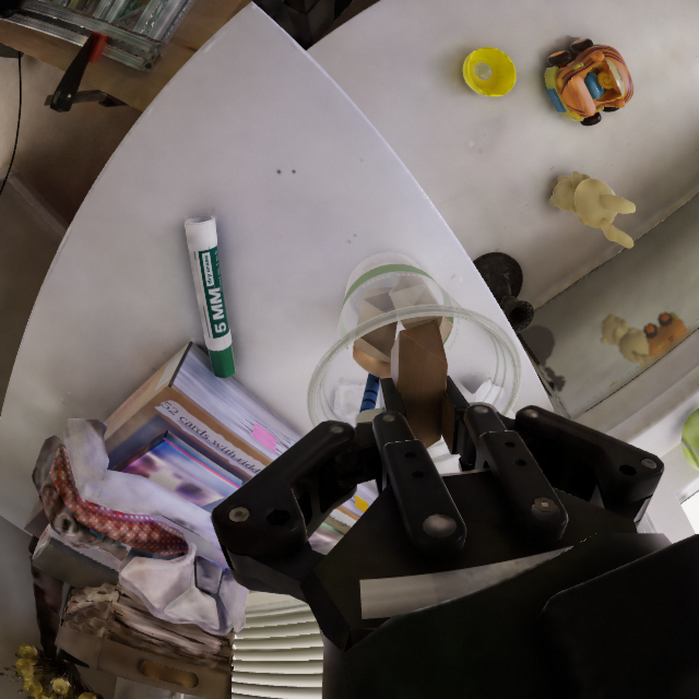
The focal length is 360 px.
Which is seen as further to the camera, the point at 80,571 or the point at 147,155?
the point at 80,571

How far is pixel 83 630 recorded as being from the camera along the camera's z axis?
0.944 feet

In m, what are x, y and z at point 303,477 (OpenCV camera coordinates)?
(-0.013, 0.036, 0.097)

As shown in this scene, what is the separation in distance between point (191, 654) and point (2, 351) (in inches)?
39.89

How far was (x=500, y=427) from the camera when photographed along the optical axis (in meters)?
0.11

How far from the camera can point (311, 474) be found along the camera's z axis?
0.10 m

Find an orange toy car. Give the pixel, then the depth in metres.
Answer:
(605, 85), 0.261 metres

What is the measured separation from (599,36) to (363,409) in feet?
1.75

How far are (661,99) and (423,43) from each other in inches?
14.43

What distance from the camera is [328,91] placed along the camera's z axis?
0.536ft

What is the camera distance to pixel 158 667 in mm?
398

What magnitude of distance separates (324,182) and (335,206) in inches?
0.64

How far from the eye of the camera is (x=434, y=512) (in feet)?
0.24

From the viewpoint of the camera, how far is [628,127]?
32.5 centimetres

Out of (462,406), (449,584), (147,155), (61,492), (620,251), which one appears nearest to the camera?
(449,584)

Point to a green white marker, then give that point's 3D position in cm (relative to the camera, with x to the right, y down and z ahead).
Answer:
(212, 275), at (-8.5, -4.6, 21.1)

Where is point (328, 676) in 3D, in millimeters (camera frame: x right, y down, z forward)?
(-4, 55, 43)

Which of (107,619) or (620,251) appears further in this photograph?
(620,251)

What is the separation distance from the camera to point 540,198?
1.306 ft
